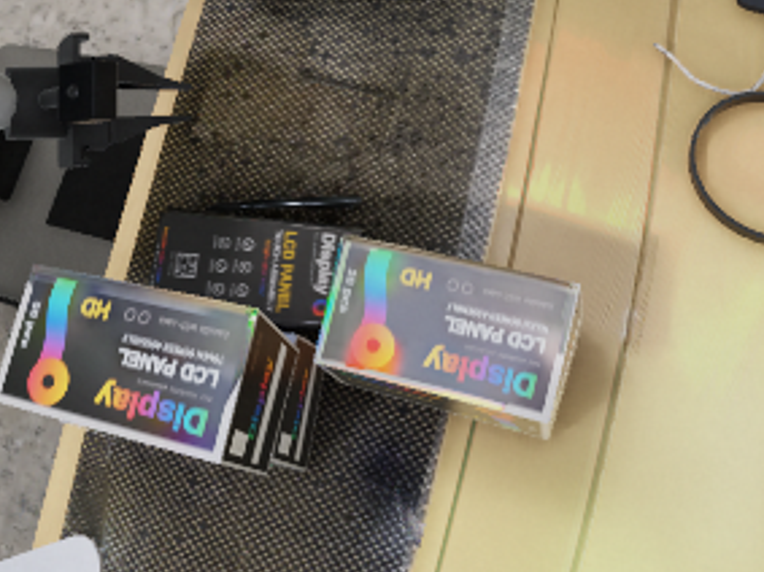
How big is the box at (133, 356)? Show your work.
Actual span ≈ 20.1 cm
Edges: (13, 324), (286, 399)
Span in pixels = √((286 - 13)² + (399 - 324)²) = 283 px
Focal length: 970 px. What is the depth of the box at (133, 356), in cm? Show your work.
Depth = focal length · actual span / span in pixels = 970 · 20.1 / 283 = 68.9 cm
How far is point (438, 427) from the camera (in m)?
0.773
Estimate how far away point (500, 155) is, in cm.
79.1
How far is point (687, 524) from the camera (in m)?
0.704
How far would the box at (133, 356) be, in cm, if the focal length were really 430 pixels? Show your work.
Depth = focal length · actual span / span in pixels = 430 · 20.1 / 283 = 30.5 cm
